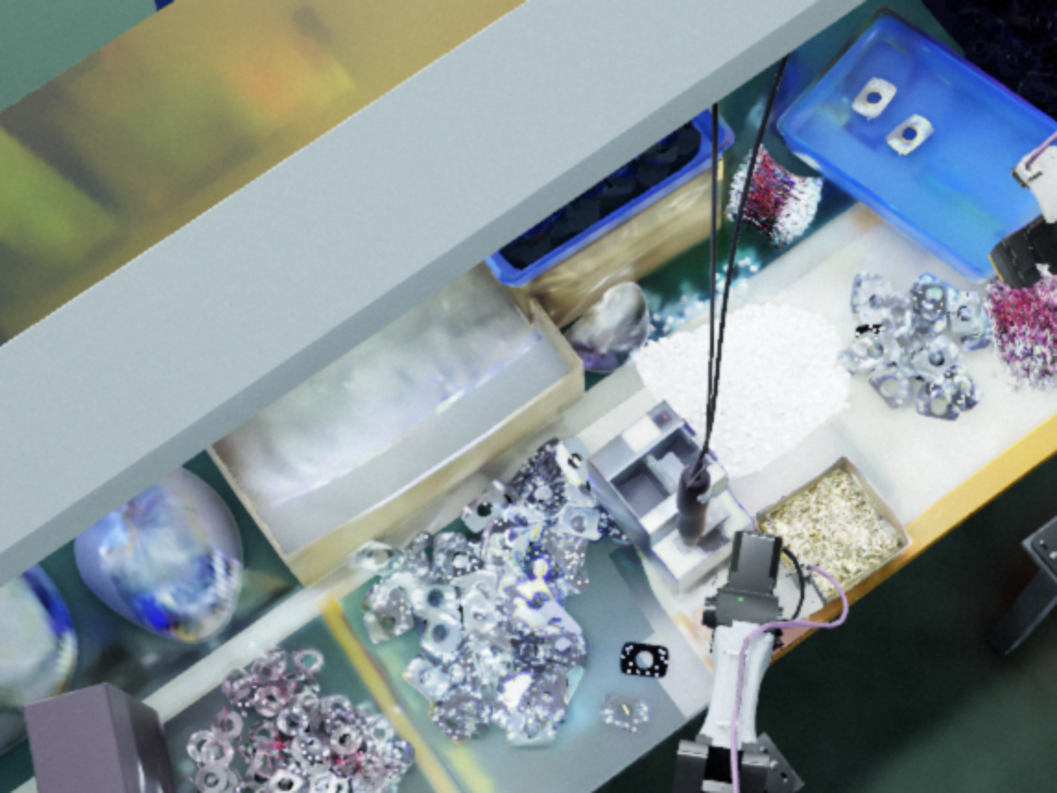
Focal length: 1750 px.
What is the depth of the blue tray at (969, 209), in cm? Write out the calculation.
True size ≈ 24.1 cm
Edges: (876, 212), (979, 70)
Size in the image = √((979 − 876)² + (212 − 70)²) = 175 px
Distance from the camera = focal length × true size ÷ size in the image = 1750 × 24.1 ÷ 175 = 241.0 cm
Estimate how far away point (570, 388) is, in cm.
224.0
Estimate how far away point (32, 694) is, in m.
2.19
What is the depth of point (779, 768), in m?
2.15
